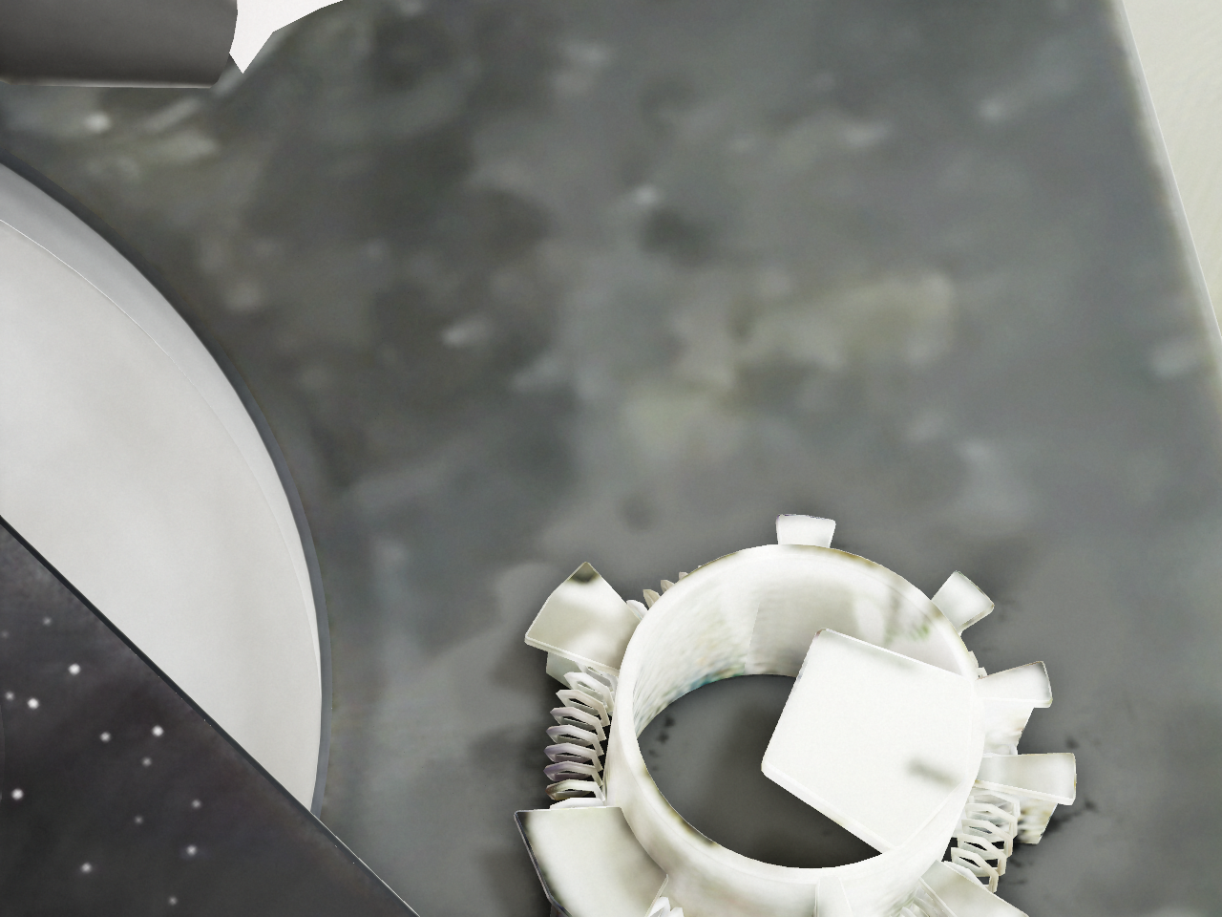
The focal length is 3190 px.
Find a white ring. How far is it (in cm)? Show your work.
Location: (903, 757)
Edge pixels: (551, 715), (1030, 715)
Span in pixels = 1030 − 551 = 479 px
Real span ≈ 6.0 cm
Distance = focal length × real span / span in pixels = 3190 × 6.0 / 479 = 40.0 cm
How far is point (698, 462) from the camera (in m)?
0.45
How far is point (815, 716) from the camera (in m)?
0.39
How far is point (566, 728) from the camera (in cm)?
40.4
